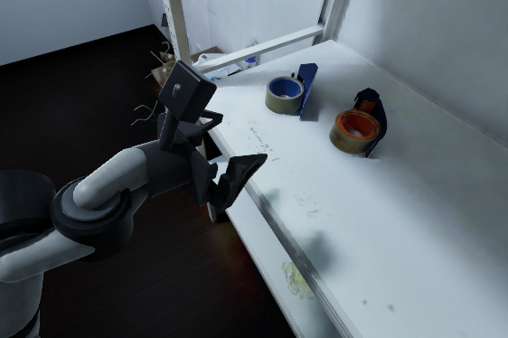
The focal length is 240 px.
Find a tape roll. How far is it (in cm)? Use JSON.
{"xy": [274, 104], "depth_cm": 57.5}
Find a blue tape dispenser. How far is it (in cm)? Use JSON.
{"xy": [307, 74], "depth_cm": 58.6}
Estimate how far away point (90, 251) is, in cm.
18.9
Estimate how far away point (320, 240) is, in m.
0.409
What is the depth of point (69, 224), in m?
0.175
